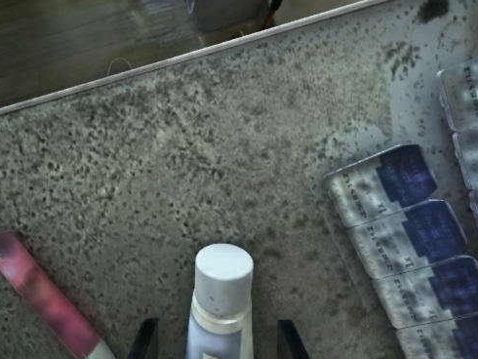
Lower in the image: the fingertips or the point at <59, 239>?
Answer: The fingertips
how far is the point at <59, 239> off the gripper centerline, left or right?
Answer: 9.2 cm to the left
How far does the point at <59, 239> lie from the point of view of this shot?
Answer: About 11.3 cm
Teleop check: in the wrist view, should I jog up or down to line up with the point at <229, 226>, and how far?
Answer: 5.1 cm up
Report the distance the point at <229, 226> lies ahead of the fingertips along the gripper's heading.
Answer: About 1.1 cm
